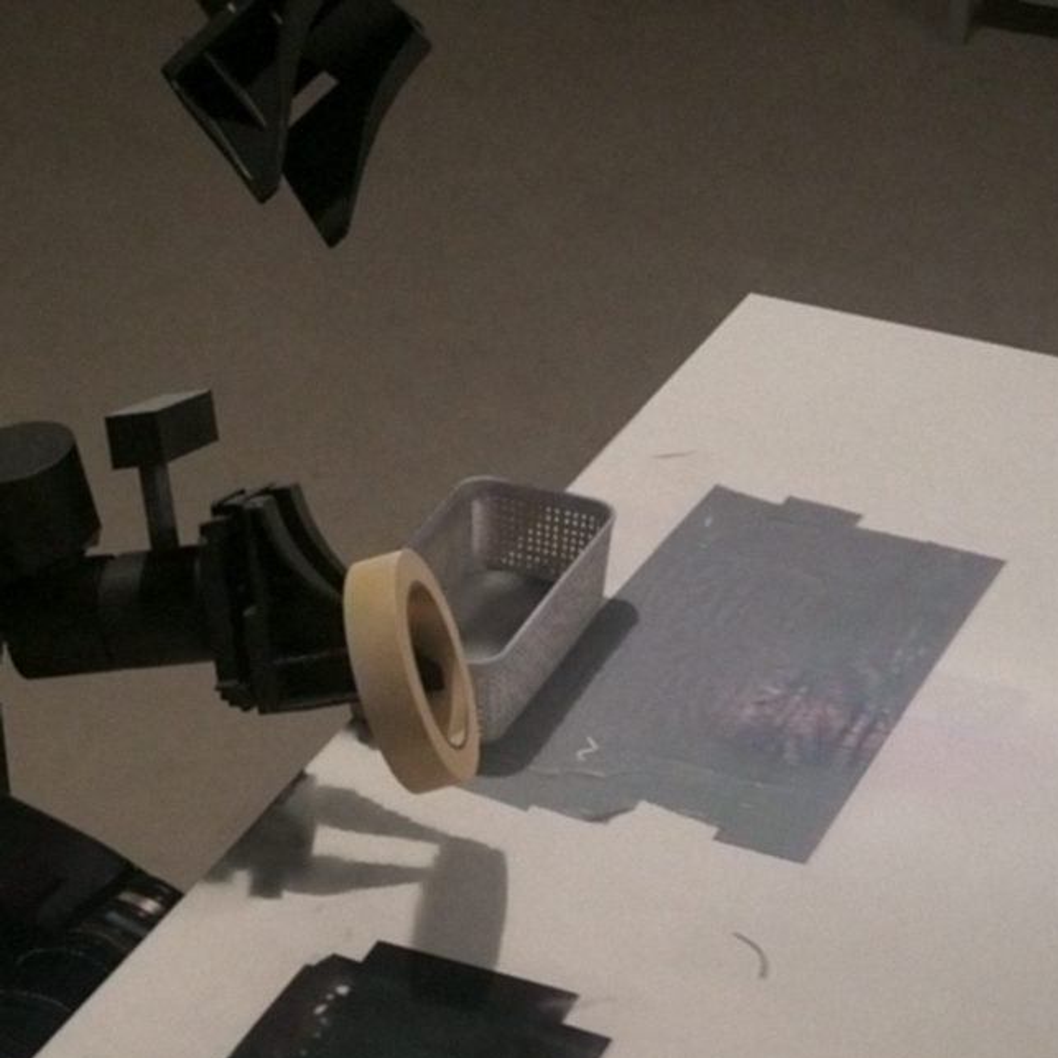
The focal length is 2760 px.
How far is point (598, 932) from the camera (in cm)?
129.3
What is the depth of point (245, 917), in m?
1.294
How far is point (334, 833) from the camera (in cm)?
135.2
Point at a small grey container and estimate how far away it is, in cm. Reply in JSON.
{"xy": [502, 601], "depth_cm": 153.3}
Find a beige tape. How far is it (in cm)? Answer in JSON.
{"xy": [446, 721], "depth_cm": 129.2}
